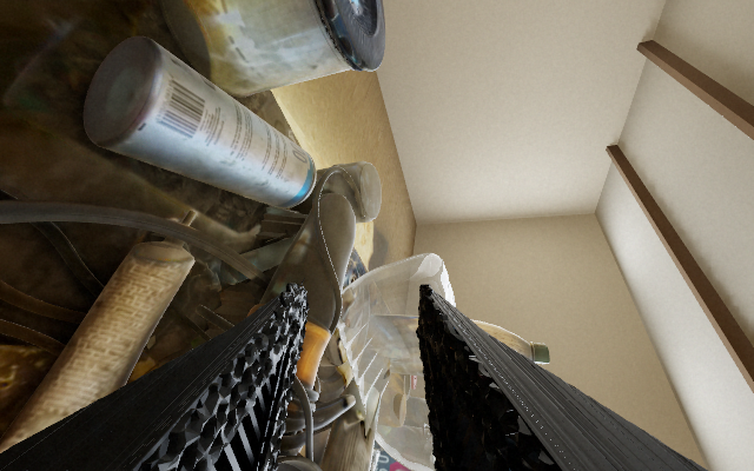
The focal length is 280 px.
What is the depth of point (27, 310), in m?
0.142
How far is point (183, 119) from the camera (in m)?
0.159
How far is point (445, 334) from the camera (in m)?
0.070
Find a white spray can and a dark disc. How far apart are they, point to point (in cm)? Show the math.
White spray can: pixel (138, 77), depth ≈ 15.8 cm
Dark disc: pixel (362, 38), depth ≈ 21.1 cm
Gap in the image plane ≈ 13.8 cm
Depth gap = 21.1 − 15.8 = 5.3 cm
Distance = √(gap in the image plane² + depth gap²) = √(13.8² + 5.3²) = 14.8 cm
